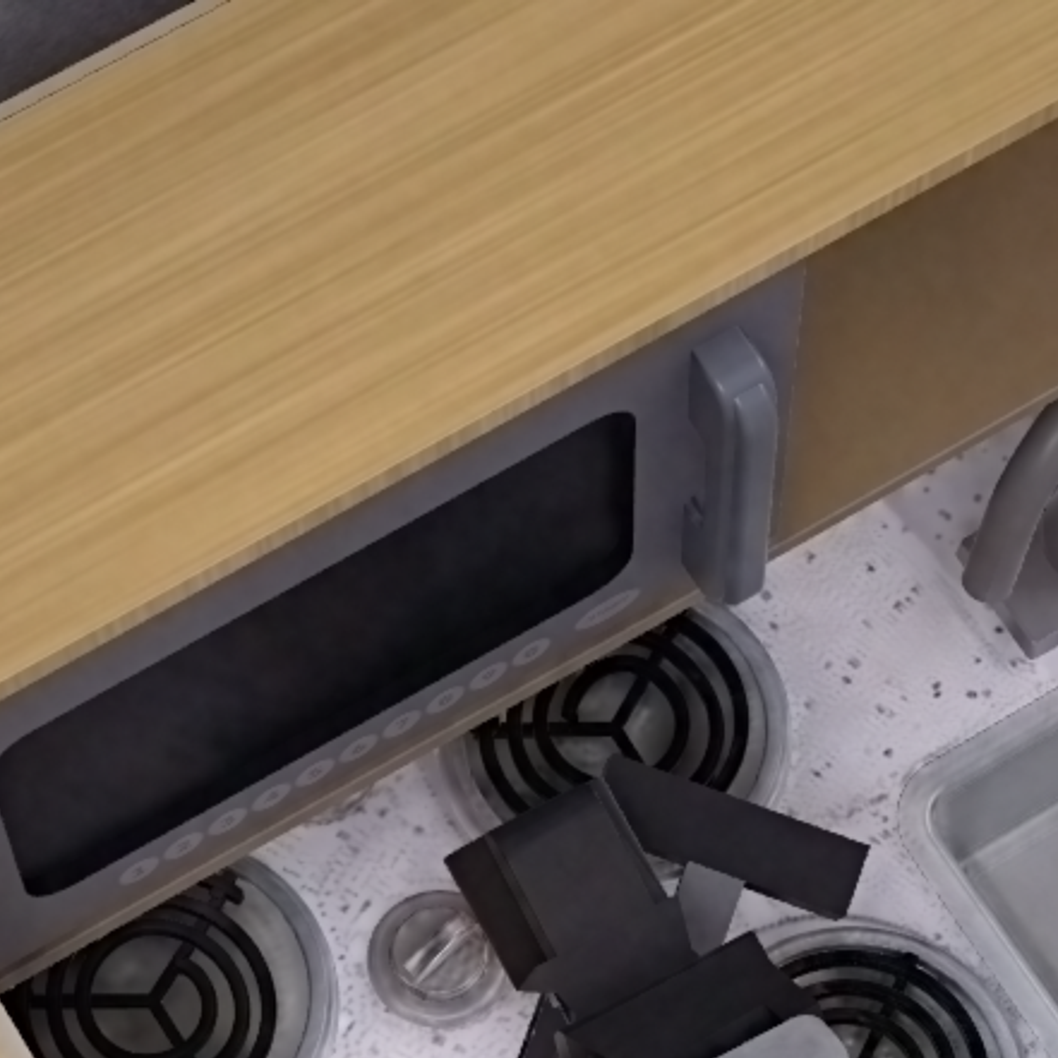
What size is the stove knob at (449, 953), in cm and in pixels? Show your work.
Real span ≈ 3.5 cm
Endpoints: (391, 953), (486, 953)
Apparent span = 486 − 391 = 95 px
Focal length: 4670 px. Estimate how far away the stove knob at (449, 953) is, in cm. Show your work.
Depth = focal length × real span / apparent span = 4670 × 3.5 / 95 = 172.1 cm
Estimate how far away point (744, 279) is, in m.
1.345
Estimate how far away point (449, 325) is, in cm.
133.5
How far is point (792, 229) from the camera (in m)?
1.345
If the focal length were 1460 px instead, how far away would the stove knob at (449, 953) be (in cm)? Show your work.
Depth = focal length × real span / apparent span = 1460 × 3.5 / 95 = 53.8 cm
